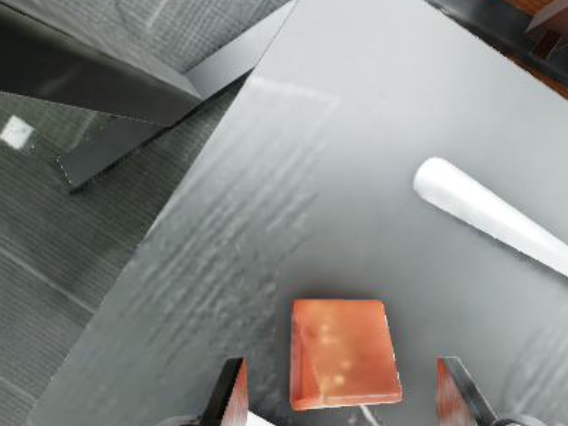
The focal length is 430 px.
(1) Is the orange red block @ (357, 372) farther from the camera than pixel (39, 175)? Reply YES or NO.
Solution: NO
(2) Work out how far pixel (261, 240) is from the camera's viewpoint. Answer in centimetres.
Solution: The camera is 18.4 centimetres from pixel (261, 240).
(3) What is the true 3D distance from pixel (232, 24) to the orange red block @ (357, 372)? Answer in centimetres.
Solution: It comes to 85.7 centimetres.
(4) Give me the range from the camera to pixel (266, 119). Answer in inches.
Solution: Depth: 7.0 inches.
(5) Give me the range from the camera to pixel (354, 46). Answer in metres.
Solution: Somewhere near 0.170 metres.
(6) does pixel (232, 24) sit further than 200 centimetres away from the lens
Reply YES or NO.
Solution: NO
